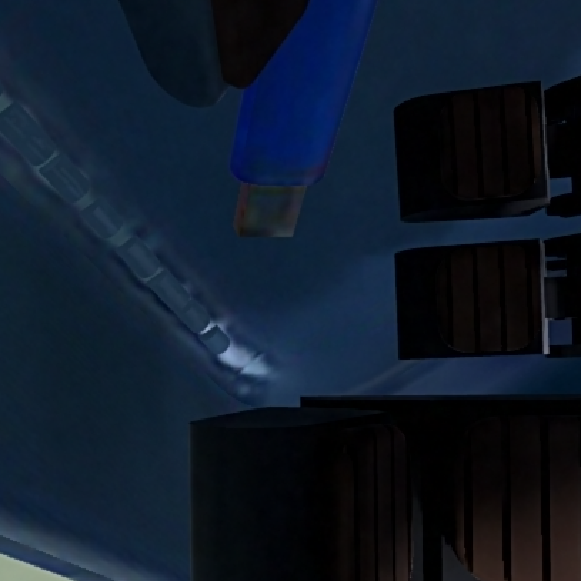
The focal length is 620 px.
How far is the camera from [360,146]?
0.13 m

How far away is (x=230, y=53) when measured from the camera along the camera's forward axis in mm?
80

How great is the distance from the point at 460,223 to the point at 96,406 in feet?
0.33

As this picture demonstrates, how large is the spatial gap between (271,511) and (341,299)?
11.3cm

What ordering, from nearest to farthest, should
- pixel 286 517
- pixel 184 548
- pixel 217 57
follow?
pixel 286 517 → pixel 217 57 → pixel 184 548

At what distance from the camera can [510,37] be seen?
13.0 cm

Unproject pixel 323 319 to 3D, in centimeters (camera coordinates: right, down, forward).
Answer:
(0.8, 0.8, 15.9)

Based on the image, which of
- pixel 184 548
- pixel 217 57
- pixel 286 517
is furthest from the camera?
pixel 184 548

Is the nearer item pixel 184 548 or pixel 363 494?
pixel 363 494

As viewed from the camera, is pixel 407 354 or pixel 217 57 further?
pixel 407 354

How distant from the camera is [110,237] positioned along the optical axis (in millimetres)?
121

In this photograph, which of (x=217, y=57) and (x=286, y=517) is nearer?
(x=286, y=517)

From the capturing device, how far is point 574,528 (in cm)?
6.4

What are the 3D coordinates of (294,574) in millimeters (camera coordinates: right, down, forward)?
(0, 22, 46)

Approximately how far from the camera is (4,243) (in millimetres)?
96

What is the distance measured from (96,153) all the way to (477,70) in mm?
76

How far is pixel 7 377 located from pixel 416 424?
5.4cm

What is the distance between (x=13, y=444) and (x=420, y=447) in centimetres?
5.2

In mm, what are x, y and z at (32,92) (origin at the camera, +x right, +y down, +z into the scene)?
(-41, -31, 99)

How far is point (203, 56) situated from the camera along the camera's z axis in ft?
0.27

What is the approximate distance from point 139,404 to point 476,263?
2.54 inches

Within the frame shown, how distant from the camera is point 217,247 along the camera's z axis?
132 millimetres

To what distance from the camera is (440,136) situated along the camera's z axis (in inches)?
4.35
